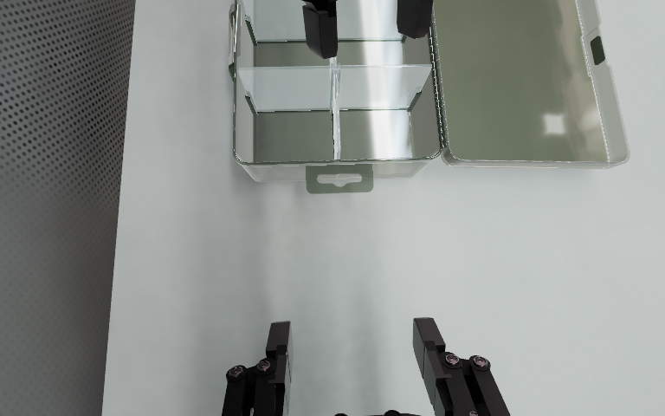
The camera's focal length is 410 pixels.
**Question:** lateral offset of the long clear divider located at (357, 93) from the gripper fingers? Use inches.
**Answer:** Right 0.4 inches.

**Question:** What distance is the short clear divider located at (338, 151) from the robot's fingertips? Use inches.
**Answer:** 3.7 inches.

**Question:** Up-down offset from the TCP line to the long clear divider located at (357, 93), per the wrist camera? Use inches.
**Answer:** Up 3.5 inches.

**Question:** how far is the spot at (65, 393) off the gripper centerline, left or right? Use inches.
**Answer:** Left 6.6 inches.

